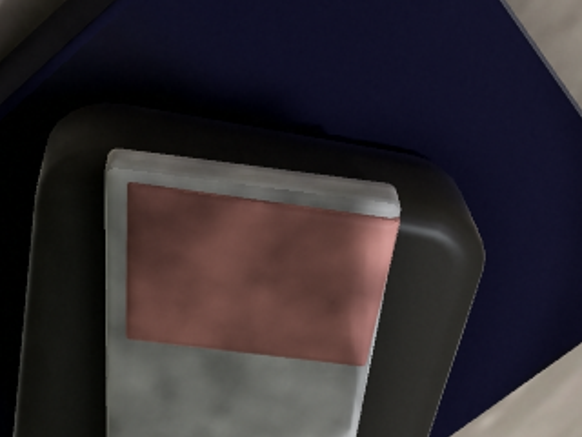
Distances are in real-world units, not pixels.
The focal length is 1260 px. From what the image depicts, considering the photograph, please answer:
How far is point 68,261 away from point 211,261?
0.094 ft

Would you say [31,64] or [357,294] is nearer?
[357,294]

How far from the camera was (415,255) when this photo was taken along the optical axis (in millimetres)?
231

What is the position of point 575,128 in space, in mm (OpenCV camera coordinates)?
(55, -17, 252)

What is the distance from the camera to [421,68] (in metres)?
0.245

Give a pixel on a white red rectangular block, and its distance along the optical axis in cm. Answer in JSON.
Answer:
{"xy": [208, 343], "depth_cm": 22.6}

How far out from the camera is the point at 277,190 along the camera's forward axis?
0.703ft

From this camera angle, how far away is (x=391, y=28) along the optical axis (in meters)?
0.242

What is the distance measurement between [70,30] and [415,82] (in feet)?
0.224

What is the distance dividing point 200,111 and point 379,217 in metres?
0.049

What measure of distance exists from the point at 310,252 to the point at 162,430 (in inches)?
1.85

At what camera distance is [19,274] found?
262 millimetres

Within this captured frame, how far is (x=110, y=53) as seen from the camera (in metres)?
0.241

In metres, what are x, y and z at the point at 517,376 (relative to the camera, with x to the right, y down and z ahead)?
(0.049, 0.034, 0.278)

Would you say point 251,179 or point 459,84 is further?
point 459,84

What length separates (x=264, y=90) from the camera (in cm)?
24.6

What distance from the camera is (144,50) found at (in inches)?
9.49

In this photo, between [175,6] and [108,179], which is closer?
[108,179]
